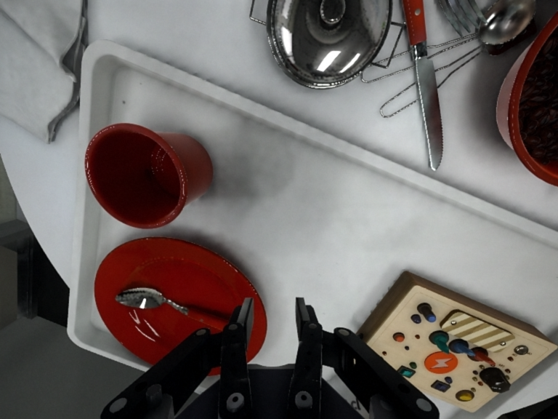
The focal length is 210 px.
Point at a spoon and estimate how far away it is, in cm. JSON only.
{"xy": [152, 295], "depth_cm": 32.7}
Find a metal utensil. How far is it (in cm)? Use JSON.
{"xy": [500, 14], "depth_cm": 18.5}
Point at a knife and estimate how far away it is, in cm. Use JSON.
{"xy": [426, 80], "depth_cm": 20.8}
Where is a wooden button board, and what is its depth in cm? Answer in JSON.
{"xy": [474, 362], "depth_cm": 27.7}
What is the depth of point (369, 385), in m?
0.105
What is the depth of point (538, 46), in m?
0.153
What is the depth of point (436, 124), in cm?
22.0
